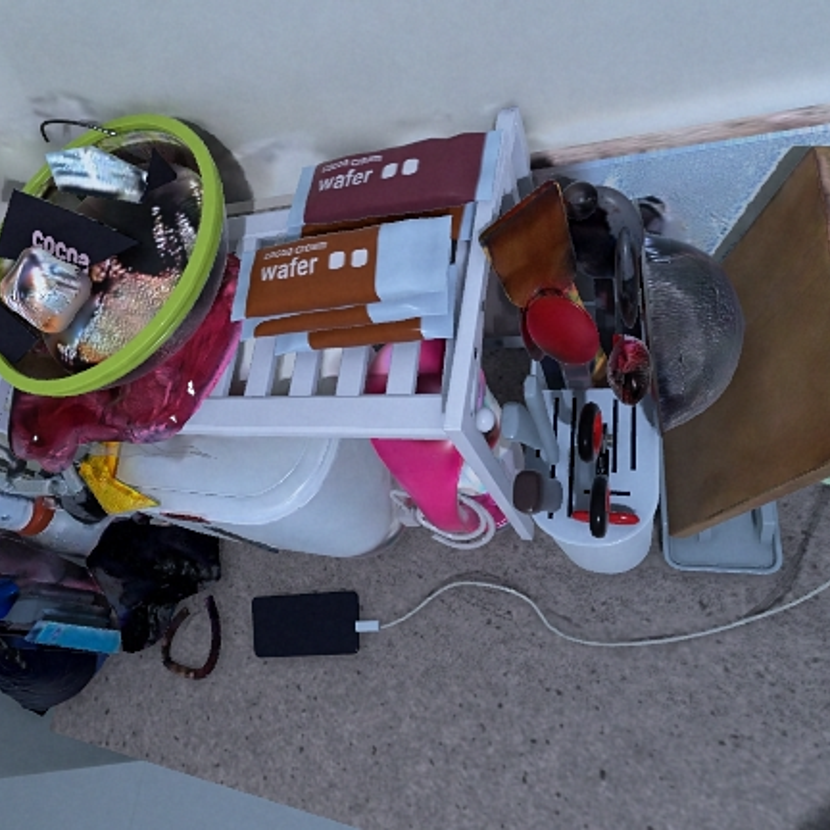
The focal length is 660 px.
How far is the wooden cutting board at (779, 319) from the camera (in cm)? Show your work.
True size ≈ 22.8 cm
Edge pixels: (779, 186), (779, 499)
Size in pixels = 499 - 186 = 313 px
Depth = focal length · true size / size in pixels = 660 · 22.8 / 313 = 48.1 cm
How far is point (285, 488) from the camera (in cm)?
55.1
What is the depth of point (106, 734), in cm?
88.0
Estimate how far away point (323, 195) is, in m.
0.52
